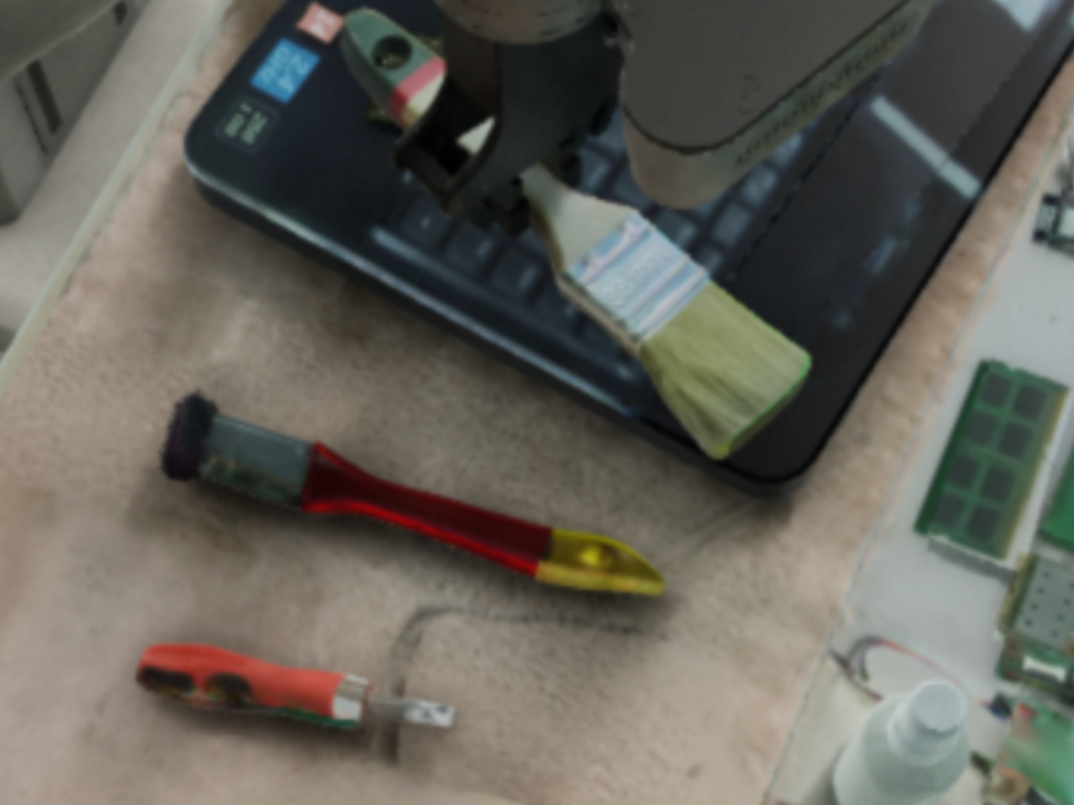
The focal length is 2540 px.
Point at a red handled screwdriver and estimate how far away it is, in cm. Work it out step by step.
Pixel: (229, 682)
Edges: (139, 663), (456, 726)
Apparent span = sqrt((456 - 139)**2 + (726 - 663)**2) = 323 px
Physical span ~ 10.7 cm
Distance = focal length * physical span / apparent span = 2540 * 10.7 / 323 = 84.1 cm
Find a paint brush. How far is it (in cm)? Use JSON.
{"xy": [704, 324], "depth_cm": 80.7}
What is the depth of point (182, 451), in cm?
85.7
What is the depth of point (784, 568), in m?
0.85
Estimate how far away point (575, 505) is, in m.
0.86
